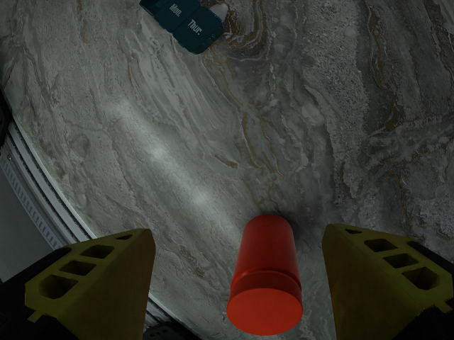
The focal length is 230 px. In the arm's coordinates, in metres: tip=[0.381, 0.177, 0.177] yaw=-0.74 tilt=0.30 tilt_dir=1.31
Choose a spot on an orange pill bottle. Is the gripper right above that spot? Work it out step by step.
Orange pill bottle: at (267, 249)
Going straight down, the gripper lands at: (255, 167)
Error right in the picture ≈ 0.014 m
Error up in the picture ≈ -0.047 m
Picture right, in the arm's axes = (cos(yaw), sin(yaw)) = (cos(-0.74), sin(-0.74)) = (0.738, -0.674)
Picture up, in the arm's axes = (-sin(yaw), cos(yaw)) = (0.674, 0.738)
Move = error right × picture right + error up × picture up = 0.014 × (0.738, -0.674) + (-0.047) × (0.674, 0.738) = (-0.021, -0.044) m
Target = tip + move = (0.381, 0.177) + (-0.021, -0.044) = (0.360, 0.133) m
Distance to move = √((-0.021)² + (-0.044)²) = 0.049 m
Lined up (within 0.02 m)? 0.049 ≥ 0.02, so no
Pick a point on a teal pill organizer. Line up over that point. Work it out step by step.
Teal pill organizer: at (189, 23)
Going straight down, the gripper lands at: (255, 167)
Error right in the picture ≈ -0.054 m
Error up in the picture ≈ 0.132 m
Picture right, in the arm's axes = (cos(yaw), sin(yaw)) = (cos(-0.74), sin(-0.74)) = (0.738, -0.674)
Picture up, in the arm's axes = (-sin(yaw), cos(yaw)) = (0.674, 0.738)
Move = error right × picture right + error up × picture up = -0.054 × (0.738, -0.674) + 0.132 × (0.674, 0.738) = (0.049, 0.134) m
Target = tip + move = (0.381, 0.177) + (0.049, 0.134) = (0.430, 0.311) m
Distance to move = √(0.049² + 0.134²) = 0.143 m
Lined up before the move (within 0.02 m)? 0.143 ≥ 0.02, so no
